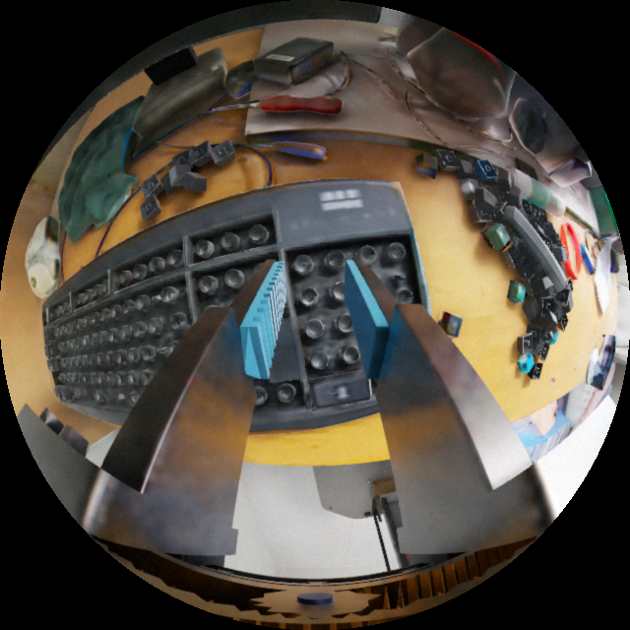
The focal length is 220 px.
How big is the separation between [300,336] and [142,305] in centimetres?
12.5

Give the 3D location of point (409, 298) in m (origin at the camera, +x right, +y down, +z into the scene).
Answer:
(0.059, -0.010, 0.127)

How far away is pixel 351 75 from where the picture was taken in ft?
0.37

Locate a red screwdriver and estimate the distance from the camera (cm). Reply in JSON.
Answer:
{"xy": [293, 103], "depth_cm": 10.5}

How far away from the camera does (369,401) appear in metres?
0.12

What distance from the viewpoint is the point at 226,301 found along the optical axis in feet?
0.43

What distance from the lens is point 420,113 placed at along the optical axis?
0.12 meters

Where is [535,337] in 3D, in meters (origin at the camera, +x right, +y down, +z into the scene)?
(0.209, 0.021, 0.130)

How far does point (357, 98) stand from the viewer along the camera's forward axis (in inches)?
4.57

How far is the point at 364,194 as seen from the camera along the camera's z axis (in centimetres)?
11.5

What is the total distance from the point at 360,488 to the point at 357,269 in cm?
77.3

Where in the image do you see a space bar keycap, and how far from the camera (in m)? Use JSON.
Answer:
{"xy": [529, 231], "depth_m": 0.105}

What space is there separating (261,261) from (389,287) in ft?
0.27

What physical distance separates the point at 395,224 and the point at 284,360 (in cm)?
10.3

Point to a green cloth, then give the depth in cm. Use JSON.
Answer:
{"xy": [107, 196], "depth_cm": 12.3}

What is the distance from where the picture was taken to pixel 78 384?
0.14 m

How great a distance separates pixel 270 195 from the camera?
11.5cm
